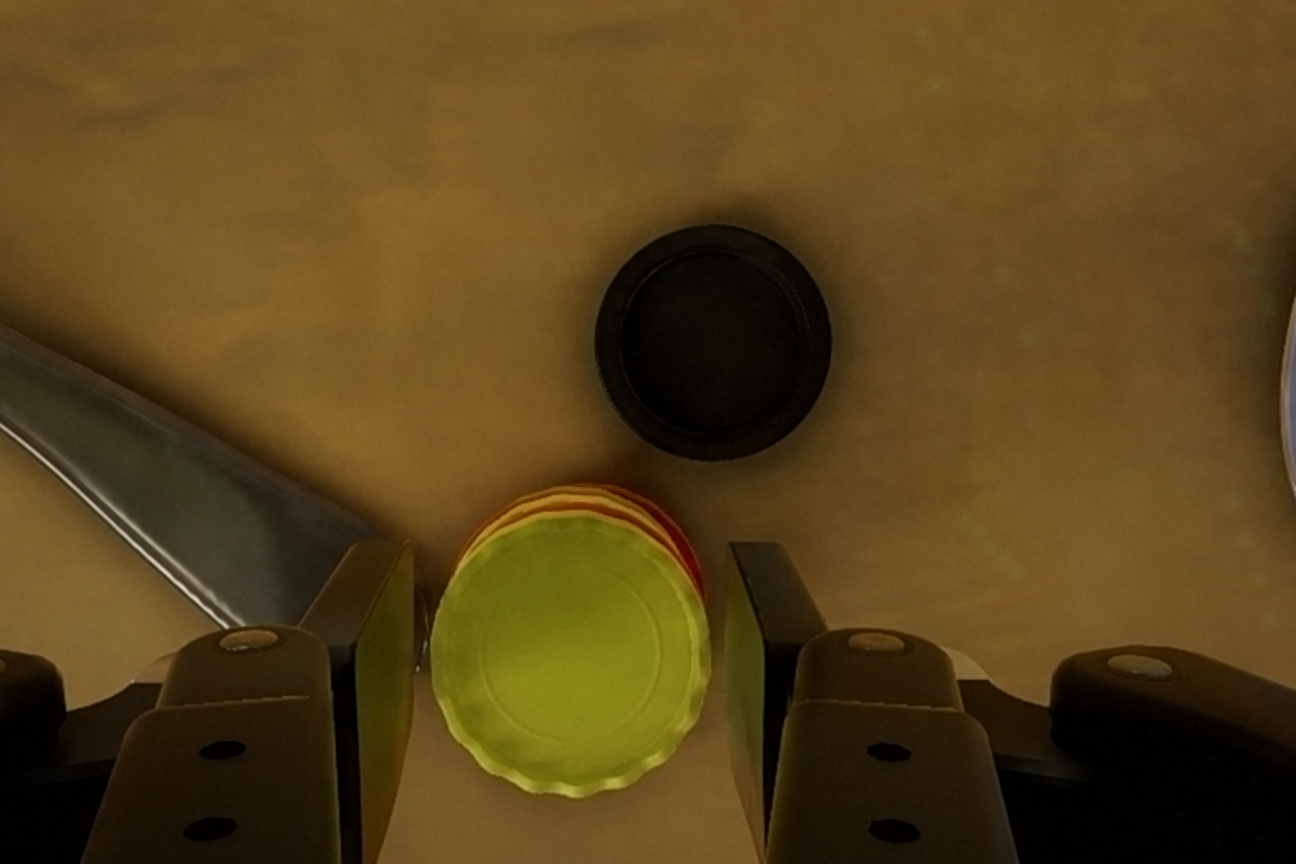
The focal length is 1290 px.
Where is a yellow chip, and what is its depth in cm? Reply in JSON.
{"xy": [620, 648], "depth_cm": 14.8}
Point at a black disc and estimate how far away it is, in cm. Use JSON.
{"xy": [746, 371], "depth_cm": 17.6}
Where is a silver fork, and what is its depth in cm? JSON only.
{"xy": [251, 544], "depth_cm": 17.8}
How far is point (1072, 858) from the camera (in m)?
0.090
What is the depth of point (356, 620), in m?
0.114
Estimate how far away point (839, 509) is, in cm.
18.2
